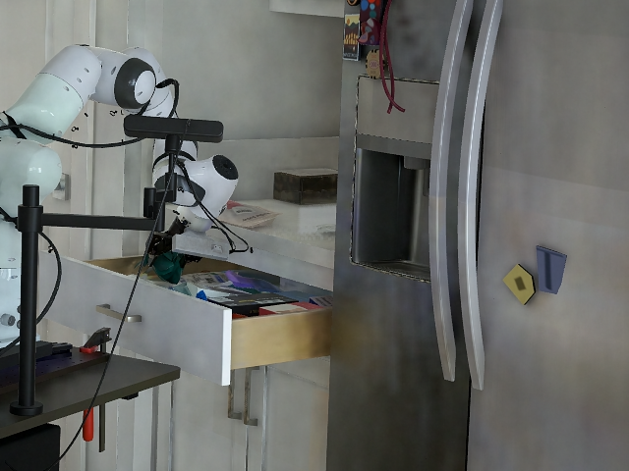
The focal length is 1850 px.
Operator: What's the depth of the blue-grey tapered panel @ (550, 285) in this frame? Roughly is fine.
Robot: About 3.2m
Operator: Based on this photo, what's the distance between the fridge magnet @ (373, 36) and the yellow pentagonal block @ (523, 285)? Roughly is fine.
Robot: About 0.6m
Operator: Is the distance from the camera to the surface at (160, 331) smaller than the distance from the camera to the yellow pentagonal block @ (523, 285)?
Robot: No
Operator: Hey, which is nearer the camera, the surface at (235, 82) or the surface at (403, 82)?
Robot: The surface at (403, 82)
